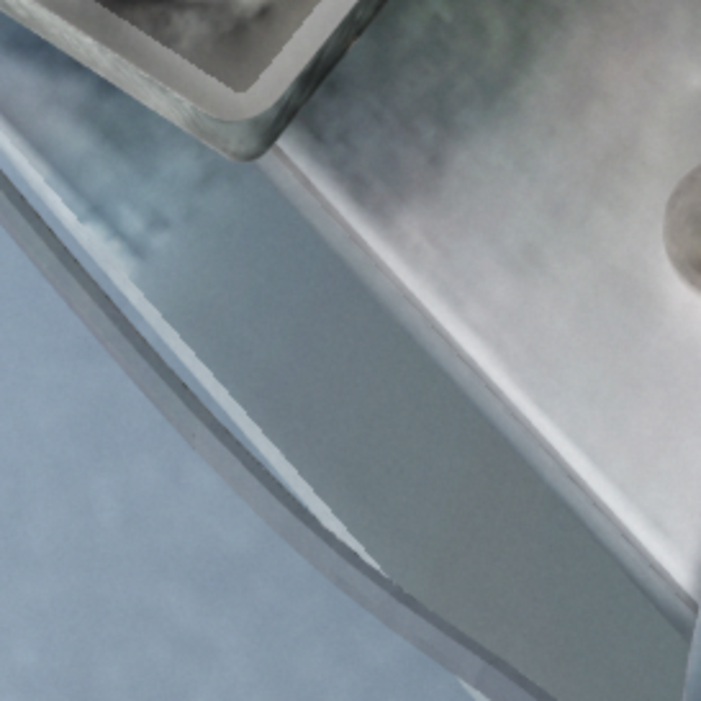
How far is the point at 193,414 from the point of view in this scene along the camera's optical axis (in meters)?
1.587

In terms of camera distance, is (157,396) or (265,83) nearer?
(265,83)

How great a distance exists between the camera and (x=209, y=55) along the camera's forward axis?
1.382 meters

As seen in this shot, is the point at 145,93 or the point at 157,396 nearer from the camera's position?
the point at 145,93

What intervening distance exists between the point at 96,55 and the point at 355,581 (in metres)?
0.250

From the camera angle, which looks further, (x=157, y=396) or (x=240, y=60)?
(x=157, y=396)

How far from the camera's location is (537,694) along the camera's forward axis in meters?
1.396

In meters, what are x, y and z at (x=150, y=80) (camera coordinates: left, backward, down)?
(0.066, -1.341, -0.089)

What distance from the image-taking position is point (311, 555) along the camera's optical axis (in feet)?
4.976

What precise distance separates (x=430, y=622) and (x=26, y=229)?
314mm

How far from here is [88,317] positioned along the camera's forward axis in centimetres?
164.2

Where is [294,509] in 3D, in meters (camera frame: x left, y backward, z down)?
(0.021, -1.534, 0.060)

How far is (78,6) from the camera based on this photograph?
139.2 cm

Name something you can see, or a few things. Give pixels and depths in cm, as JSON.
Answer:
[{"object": "hose", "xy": [240, 463], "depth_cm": 156.1}]

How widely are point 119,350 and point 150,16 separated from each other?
263 mm

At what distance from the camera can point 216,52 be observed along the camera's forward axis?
4.533 feet

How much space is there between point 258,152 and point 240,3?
0.080 metres

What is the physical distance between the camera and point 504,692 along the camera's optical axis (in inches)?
55.40
